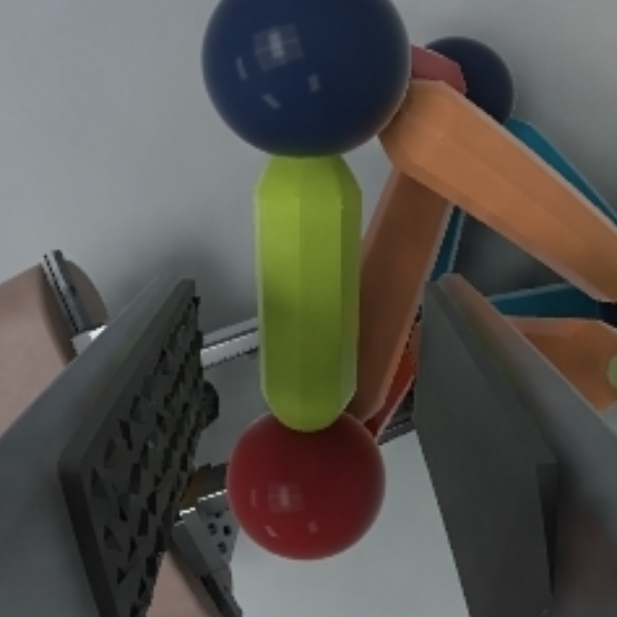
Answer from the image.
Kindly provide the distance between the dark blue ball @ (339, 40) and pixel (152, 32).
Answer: 19.1 centimeters or so.
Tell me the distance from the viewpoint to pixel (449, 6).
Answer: Roughly 16.2 centimeters.
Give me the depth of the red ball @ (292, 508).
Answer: Roughly 10.0 centimeters from the viewpoint.
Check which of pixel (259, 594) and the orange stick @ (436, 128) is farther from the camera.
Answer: My answer is pixel (259, 594).
